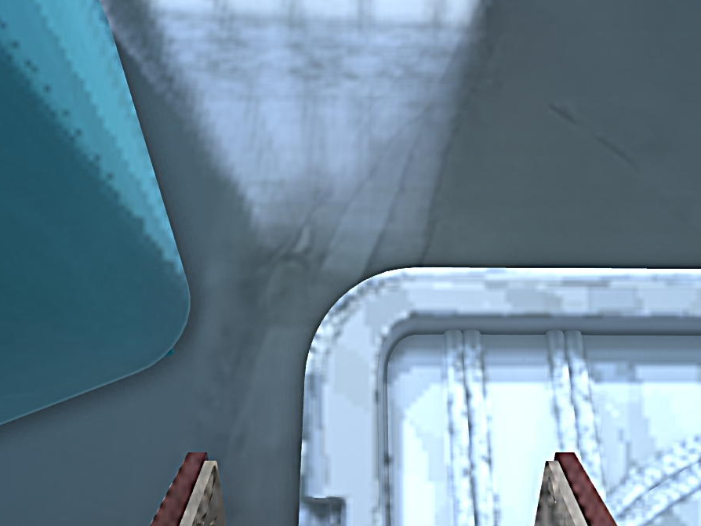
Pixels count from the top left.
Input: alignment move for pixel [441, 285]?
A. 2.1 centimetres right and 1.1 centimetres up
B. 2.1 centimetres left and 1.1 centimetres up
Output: A
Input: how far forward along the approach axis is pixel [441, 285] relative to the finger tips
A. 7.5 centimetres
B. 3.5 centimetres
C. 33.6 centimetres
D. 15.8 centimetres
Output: A
